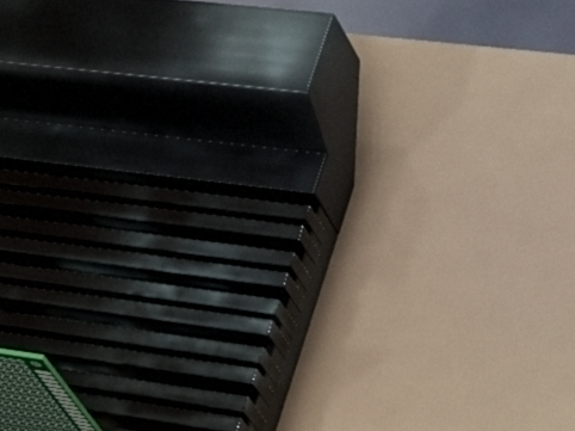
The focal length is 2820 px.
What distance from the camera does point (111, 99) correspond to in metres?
0.854

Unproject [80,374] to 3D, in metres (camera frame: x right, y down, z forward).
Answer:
(-0.060, 0.046, 0.824)

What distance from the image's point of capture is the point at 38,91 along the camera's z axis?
34.01 inches

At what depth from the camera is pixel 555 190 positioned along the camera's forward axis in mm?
838

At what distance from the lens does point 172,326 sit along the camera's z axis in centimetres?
82.7

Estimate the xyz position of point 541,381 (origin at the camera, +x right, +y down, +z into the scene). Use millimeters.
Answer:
(73, 47, 807)

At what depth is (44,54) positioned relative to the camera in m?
0.857

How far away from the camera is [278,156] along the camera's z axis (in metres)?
0.842

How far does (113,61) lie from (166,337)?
87 mm

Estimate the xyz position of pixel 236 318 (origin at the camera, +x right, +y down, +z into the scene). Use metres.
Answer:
(-0.015, 0.030, 0.818)

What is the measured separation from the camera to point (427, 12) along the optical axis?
2063 millimetres

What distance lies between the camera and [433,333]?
2.709 feet

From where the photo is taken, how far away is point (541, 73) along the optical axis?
0.861 metres

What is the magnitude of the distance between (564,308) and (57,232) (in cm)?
15.5
